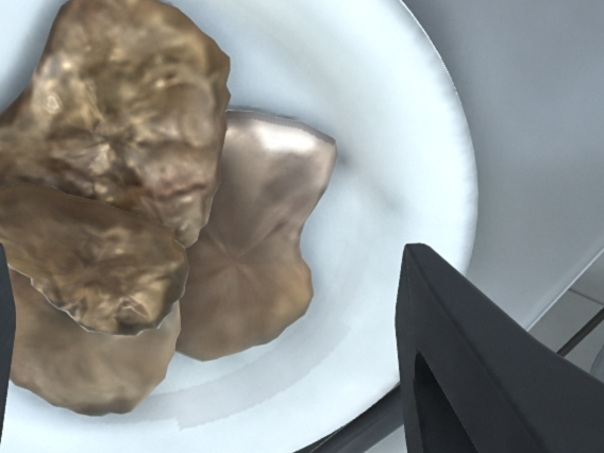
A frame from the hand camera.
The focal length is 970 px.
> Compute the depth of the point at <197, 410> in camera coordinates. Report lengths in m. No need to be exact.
0.34 metres
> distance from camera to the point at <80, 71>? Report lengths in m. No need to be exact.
0.25 metres
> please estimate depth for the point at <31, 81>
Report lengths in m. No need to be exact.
0.26 metres
